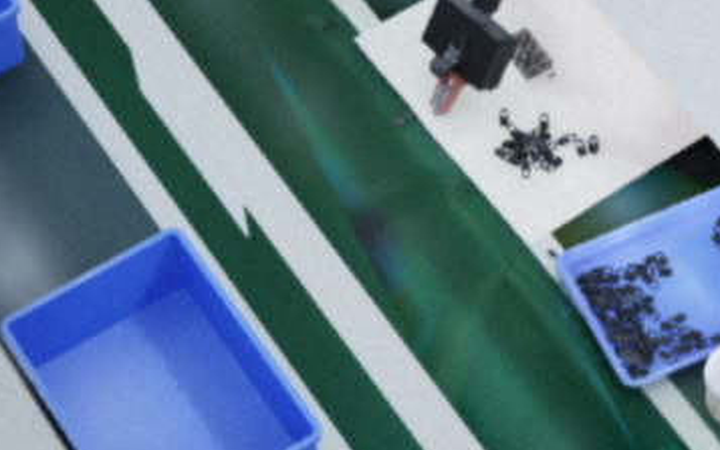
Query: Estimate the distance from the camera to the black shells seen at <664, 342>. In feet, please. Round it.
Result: 13 ft
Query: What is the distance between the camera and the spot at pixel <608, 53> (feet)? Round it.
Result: 14 ft
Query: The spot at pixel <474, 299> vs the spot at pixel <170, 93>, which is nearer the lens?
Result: the spot at pixel <170, 93>
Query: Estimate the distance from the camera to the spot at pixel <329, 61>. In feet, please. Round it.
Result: 14 ft
